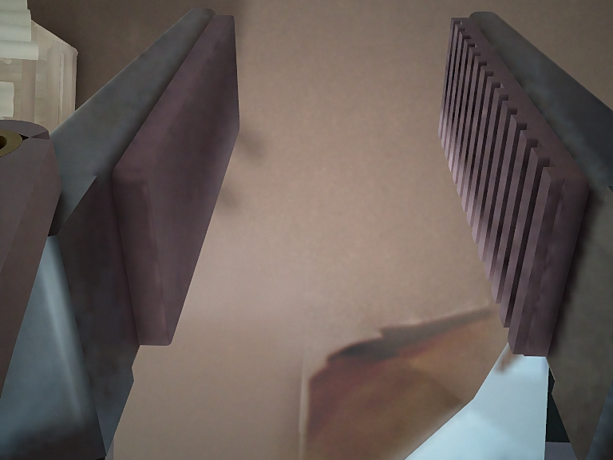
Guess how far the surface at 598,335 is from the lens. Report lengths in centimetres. 5.2
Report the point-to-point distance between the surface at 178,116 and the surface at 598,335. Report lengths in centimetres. 4.4
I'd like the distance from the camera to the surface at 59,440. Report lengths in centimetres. 5.4
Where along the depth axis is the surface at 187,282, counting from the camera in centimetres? 7.3
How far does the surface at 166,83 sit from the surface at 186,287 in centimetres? 2.3
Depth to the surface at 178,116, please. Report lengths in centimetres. 6.7
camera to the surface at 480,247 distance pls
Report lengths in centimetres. 7.9
